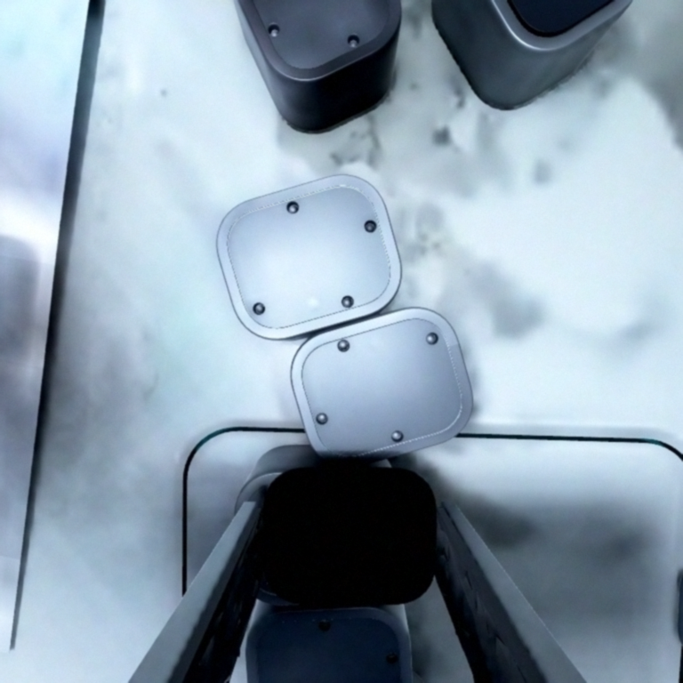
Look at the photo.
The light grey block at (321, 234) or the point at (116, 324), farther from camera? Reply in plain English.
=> The point at (116, 324) is more distant.
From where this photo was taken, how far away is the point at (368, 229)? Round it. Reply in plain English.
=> Somewhere near 9 centimetres.
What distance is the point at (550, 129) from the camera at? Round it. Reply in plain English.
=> Looks like 10 centimetres.
